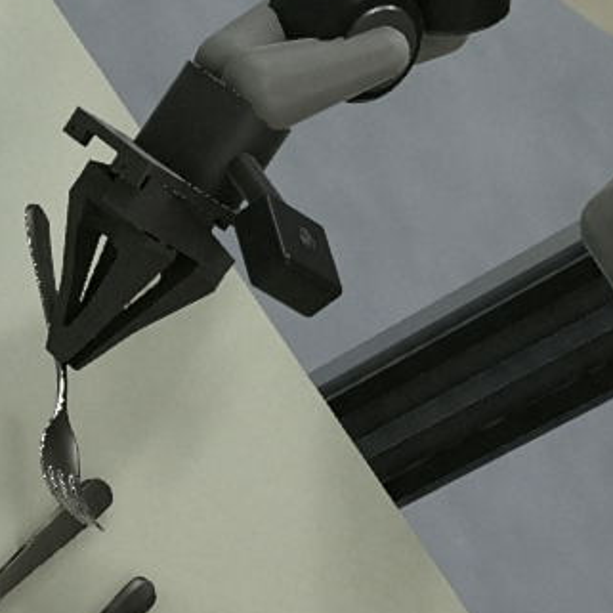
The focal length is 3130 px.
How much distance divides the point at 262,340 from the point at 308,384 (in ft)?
0.119

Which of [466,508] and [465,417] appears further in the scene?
[466,508]

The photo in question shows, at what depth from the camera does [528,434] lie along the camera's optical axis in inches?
81.32

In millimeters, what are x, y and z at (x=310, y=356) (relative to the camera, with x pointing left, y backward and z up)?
(-4, -2922, -46)

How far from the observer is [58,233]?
1597 millimetres

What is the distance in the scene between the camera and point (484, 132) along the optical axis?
3.286 meters

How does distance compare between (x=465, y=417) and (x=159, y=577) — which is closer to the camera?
(x=159, y=577)

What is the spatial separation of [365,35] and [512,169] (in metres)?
1.894

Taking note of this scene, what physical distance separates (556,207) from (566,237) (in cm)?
128.6

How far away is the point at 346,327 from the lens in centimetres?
298.0

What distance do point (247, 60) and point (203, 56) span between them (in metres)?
0.027

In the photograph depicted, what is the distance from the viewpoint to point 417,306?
307.5 cm

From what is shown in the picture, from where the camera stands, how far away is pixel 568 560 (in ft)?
10.096

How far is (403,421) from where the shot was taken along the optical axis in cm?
209.3

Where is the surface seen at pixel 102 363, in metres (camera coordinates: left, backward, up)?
(0.103, -1.580, -0.029)

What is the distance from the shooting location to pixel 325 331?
295.4 centimetres

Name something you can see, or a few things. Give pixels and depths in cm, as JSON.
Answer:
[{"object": "metal fork", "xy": [52, 455], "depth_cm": 141.0}]
